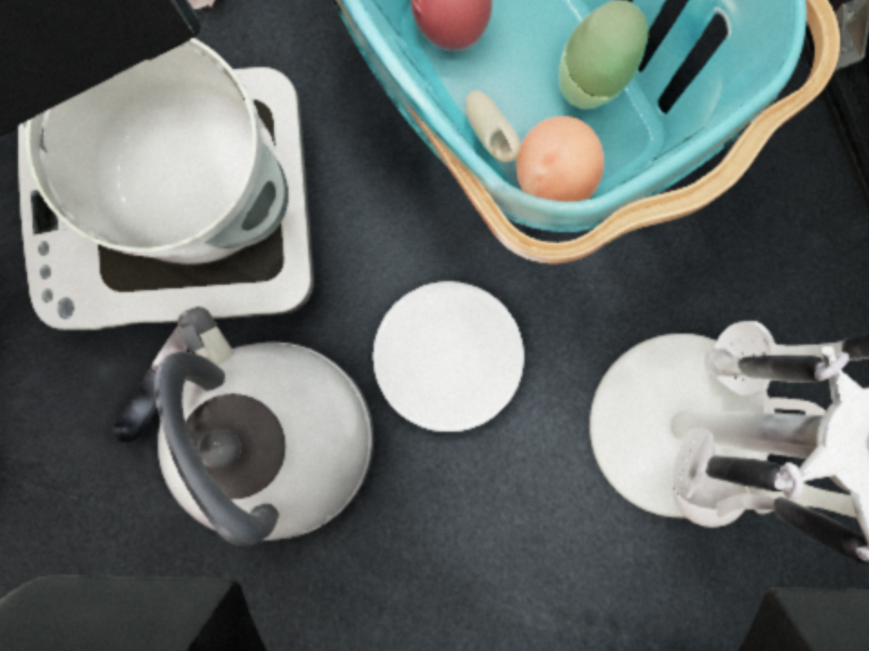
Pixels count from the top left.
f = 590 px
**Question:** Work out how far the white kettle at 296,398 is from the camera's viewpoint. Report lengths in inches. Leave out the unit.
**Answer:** 13.1

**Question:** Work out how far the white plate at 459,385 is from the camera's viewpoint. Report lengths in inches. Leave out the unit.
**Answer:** 15.5

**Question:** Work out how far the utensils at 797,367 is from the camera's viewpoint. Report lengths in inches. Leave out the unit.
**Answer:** 8.2

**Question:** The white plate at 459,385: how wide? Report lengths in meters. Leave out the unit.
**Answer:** 0.098

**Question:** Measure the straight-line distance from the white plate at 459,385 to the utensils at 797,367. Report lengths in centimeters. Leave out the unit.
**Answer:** 22.9

